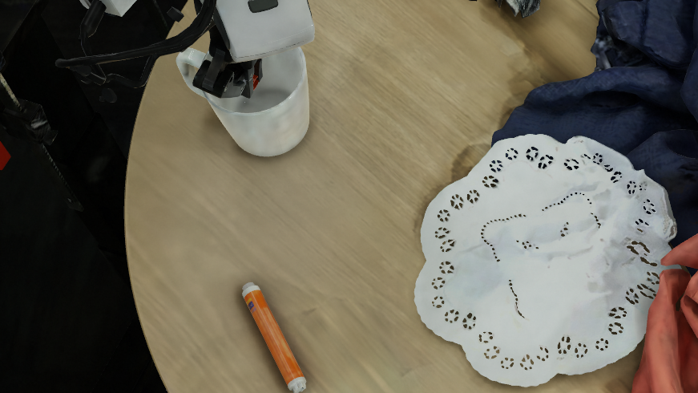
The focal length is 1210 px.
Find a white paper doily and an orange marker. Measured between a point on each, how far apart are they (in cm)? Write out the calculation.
White paper doily: at (567, 272), depth ≈ 102.0 cm
Orange marker: at (271, 336), depth ≈ 101.7 cm
Difference across the image ≈ 25.6 cm
Depth difference = 102.0 - 101.7 = 0.3 cm
Total distance = √(difference across the image² + depth difference²) = √(25.6² + 0.3²) = 25.6 cm
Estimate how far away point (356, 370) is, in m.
1.014
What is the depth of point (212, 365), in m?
1.027
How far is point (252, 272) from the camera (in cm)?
106.5
